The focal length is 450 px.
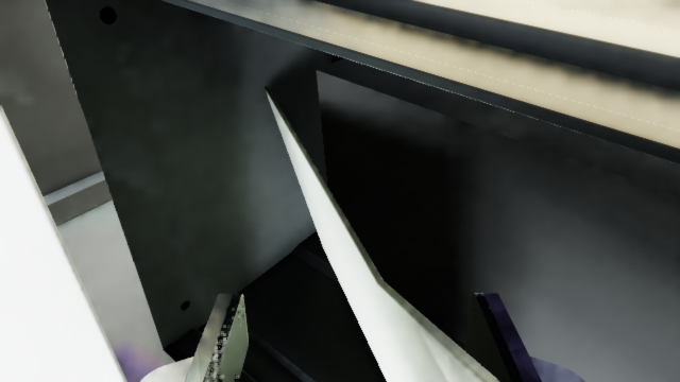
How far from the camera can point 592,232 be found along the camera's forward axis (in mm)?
234

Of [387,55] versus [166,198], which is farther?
[166,198]

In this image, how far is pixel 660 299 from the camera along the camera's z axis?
231 millimetres

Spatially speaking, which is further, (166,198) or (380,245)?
(380,245)

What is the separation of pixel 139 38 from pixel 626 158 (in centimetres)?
27.1

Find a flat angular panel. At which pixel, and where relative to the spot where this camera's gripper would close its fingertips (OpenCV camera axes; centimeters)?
(431, 351), offset (2.0, 0.8, -2.3)

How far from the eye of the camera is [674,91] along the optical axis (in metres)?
0.100

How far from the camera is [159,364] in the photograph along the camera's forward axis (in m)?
0.407

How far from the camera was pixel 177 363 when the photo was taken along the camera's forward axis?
0.115 metres

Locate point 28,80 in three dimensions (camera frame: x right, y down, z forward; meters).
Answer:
(-0.365, -0.130, 0.530)

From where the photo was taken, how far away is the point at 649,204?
20.7 centimetres

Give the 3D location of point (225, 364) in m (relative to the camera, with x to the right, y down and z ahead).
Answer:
(-0.030, 0.045, 0.117)

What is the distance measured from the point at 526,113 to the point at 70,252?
554mm

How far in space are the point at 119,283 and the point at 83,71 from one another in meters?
0.300

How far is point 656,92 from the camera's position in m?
0.099

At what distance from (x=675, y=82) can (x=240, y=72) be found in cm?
28.5

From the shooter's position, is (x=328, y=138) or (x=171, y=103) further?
(x=328, y=138)

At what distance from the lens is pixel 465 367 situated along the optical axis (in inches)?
3.80
